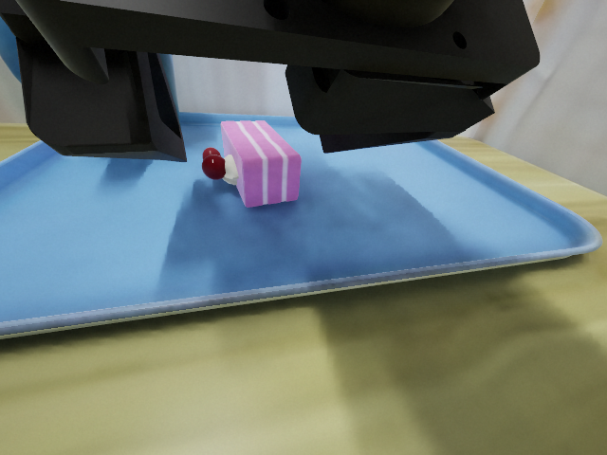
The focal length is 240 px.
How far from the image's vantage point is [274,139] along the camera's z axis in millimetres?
132

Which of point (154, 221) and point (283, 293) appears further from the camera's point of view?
point (154, 221)

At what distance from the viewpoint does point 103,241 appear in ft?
0.319

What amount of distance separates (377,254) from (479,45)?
0.074m

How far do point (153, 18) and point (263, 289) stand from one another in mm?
63

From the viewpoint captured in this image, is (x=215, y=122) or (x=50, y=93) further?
(x=215, y=122)

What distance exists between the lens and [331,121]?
6.0cm

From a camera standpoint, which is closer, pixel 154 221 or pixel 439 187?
pixel 154 221

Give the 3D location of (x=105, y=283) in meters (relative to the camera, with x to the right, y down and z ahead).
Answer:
(-0.067, 0.019, 0.082)

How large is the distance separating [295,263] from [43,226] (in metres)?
0.107

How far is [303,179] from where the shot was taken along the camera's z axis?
6.13 inches

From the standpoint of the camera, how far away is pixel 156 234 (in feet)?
0.337

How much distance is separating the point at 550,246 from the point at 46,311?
21.0 cm

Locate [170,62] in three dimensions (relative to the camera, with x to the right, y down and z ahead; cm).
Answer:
(-8.5, -10.6, 15.3)

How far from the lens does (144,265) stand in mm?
89

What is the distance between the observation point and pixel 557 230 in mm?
132

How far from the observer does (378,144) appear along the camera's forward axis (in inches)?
4.22

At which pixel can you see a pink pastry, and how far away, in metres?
(275, 170), 0.116 metres
